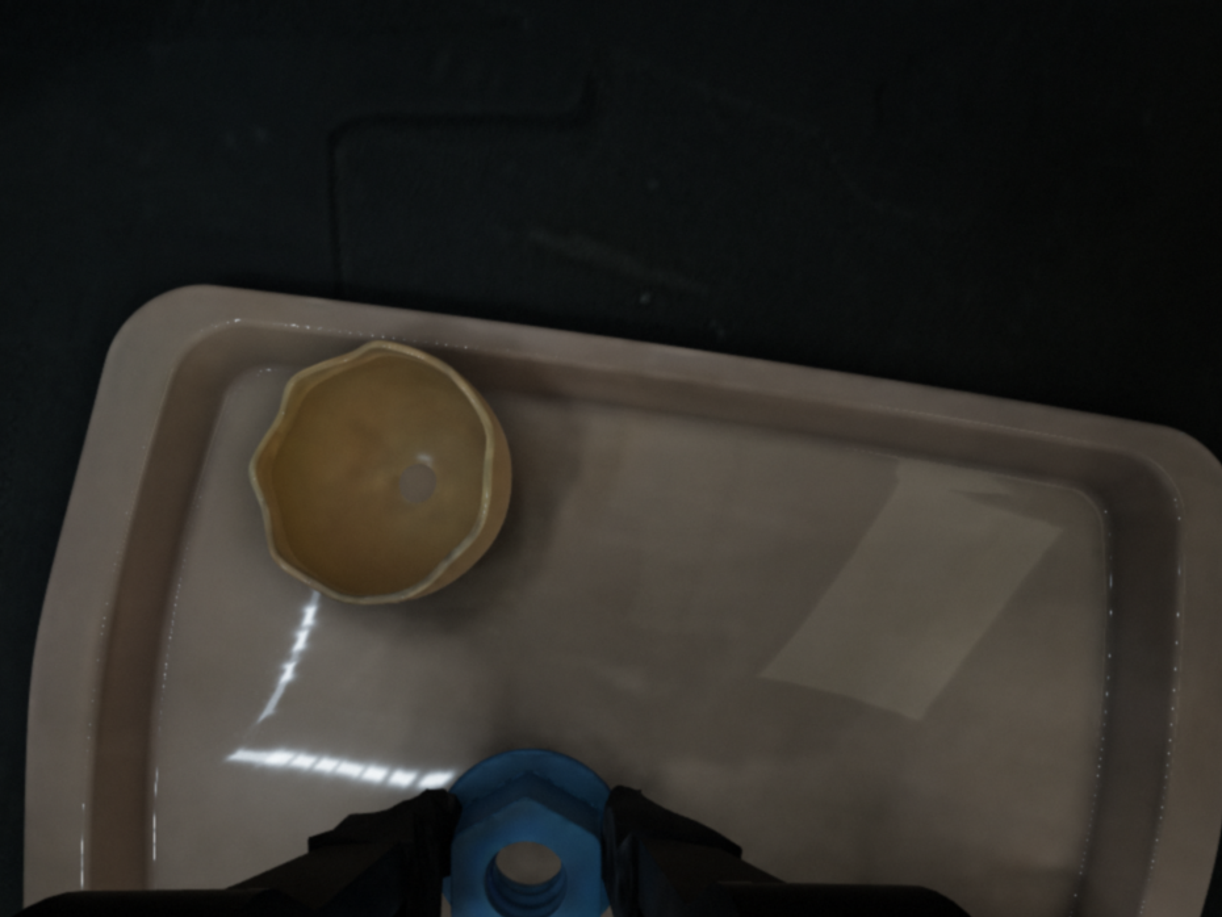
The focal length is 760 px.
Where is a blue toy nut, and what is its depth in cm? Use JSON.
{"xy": [526, 783], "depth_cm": 12.6}
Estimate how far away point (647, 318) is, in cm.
15.4
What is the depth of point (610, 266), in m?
0.154
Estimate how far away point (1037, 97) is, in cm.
15.5
